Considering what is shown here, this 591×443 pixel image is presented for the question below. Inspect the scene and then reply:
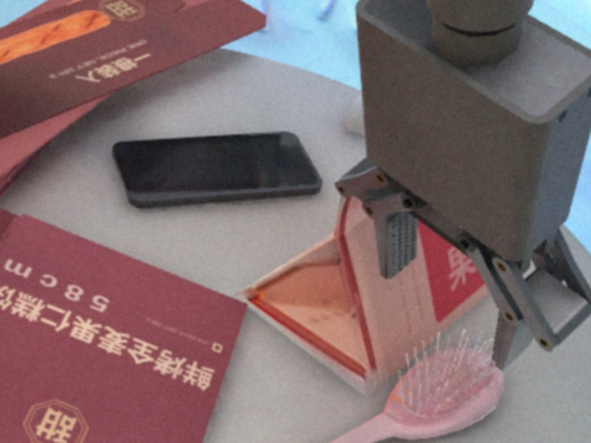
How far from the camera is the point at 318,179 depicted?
794 millimetres

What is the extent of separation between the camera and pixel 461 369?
658 millimetres

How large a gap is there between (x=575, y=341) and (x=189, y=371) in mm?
267

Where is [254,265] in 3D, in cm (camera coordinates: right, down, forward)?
(-2.8, 3.0, 72.2)

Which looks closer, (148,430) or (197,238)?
(148,430)

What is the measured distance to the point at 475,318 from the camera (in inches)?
28.38

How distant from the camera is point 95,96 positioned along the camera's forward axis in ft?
2.546

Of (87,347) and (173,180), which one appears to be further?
(173,180)

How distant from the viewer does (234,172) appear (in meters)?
0.783

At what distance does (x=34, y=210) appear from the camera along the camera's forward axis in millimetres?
725

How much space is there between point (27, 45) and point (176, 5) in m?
0.145

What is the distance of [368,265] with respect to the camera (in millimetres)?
642

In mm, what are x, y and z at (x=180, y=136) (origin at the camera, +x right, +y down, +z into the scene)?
(-88, -66, 821)

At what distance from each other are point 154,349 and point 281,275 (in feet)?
0.300

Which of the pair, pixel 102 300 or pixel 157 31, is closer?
pixel 102 300

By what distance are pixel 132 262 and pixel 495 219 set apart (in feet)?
0.934

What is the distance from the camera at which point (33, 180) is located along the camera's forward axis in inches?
29.49
